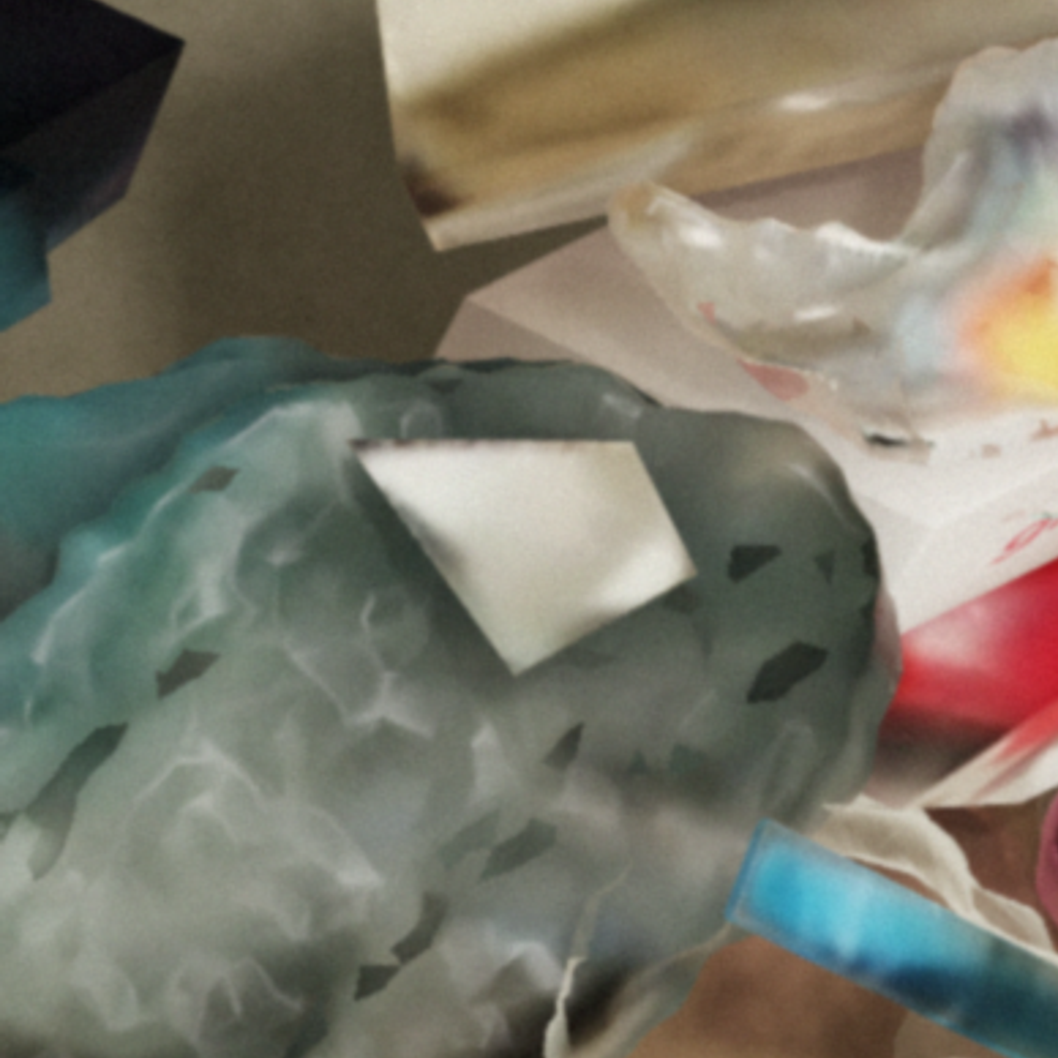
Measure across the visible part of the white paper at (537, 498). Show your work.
Actual size: about 4.4 cm
Edges: (431, 558), (632, 445)
Size in the image = sqrt((632 - 431)^2 + (558 - 445)^2) = 231 px
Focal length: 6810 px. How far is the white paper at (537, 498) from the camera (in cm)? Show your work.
Depth = focal length * actual size / size in the image = 6810 * 4.4 / 231 = 129.7 cm
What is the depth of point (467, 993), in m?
1.355
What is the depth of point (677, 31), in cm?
132.2
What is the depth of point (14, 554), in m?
1.347
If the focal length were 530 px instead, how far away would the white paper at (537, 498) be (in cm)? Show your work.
Depth = focal length * actual size / size in the image = 530 * 4.4 / 231 = 10.1 cm
